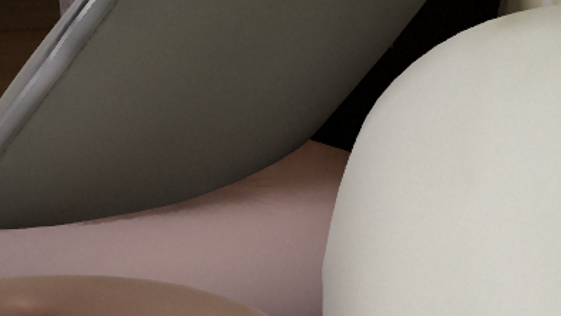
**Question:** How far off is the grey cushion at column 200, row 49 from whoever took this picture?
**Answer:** approx. 1.61m

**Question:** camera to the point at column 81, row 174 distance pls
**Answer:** approx. 1.69m

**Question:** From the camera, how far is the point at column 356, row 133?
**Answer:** approx. 2.01m

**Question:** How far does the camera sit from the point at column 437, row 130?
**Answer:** approx. 1.61m

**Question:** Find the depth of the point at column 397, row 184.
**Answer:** approx. 1.62m

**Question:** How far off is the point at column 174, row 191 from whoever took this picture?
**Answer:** approx. 1.76m

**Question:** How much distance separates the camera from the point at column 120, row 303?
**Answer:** approx. 1.60m

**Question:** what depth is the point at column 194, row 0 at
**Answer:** approx. 1.57m

